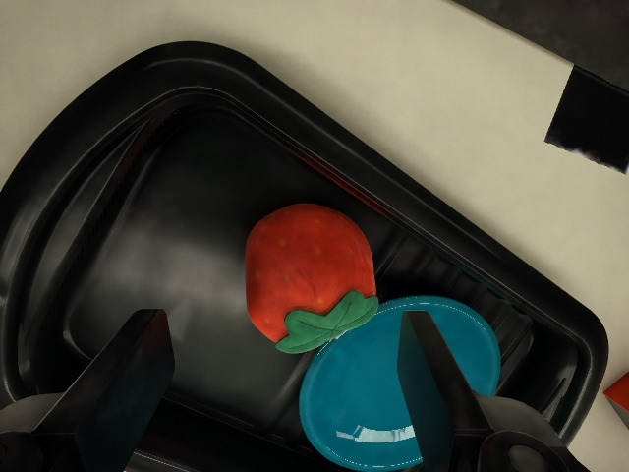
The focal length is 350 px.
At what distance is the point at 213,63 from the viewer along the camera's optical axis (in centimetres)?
10.4

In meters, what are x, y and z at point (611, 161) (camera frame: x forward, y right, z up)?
(0.169, 0.144, 0.036)

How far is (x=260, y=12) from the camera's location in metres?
0.130

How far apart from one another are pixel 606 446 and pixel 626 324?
0.085m

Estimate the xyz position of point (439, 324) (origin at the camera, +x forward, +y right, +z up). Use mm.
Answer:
(161, 58, -41)

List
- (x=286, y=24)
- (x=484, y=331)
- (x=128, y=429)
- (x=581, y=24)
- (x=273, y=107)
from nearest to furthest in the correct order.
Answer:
(x=128, y=429)
(x=273, y=107)
(x=286, y=24)
(x=484, y=331)
(x=581, y=24)

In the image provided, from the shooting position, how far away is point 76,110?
0.335 feet

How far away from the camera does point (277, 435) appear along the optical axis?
0.572 feet

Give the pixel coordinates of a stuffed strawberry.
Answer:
[301,306]

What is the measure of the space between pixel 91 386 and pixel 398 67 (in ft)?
0.478

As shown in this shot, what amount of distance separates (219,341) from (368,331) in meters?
0.066

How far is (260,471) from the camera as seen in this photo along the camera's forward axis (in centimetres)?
15.3

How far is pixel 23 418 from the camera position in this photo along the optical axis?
2.44 inches

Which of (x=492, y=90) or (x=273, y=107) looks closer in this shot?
(x=273, y=107)

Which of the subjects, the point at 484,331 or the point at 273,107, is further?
the point at 484,331

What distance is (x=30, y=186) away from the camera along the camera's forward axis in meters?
0.103

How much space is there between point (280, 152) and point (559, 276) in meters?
0.156

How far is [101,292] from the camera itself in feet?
0.468
